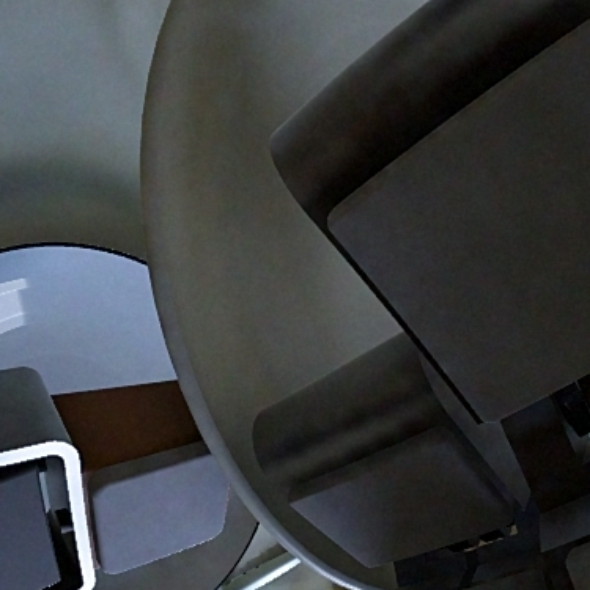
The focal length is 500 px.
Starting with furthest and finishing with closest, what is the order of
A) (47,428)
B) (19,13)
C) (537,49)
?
(19,13) → (47,428) → (537,49)

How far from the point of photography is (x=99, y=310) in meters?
0.190

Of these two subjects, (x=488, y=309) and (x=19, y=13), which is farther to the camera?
(x=19, y=13)

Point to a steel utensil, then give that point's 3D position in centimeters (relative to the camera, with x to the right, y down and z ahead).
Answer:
(233,587), at (-3.5, 16.1, 24.2)

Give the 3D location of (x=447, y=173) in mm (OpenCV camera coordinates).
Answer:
(10, -8, 33)

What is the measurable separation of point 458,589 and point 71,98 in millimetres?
213

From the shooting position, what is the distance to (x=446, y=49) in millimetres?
32

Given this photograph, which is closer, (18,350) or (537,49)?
(537,49)

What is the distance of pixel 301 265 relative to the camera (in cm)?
10.6

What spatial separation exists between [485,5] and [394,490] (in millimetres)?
55

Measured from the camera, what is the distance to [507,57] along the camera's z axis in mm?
30

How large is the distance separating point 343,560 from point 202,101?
88 mm

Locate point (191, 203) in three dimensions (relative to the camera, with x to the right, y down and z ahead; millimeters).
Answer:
(-17, -15, 78)

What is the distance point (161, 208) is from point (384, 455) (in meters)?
0.043

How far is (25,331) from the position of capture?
0.586 ft

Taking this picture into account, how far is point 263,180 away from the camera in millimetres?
99

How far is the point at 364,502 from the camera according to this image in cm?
6.3

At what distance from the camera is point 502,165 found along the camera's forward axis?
0.031m
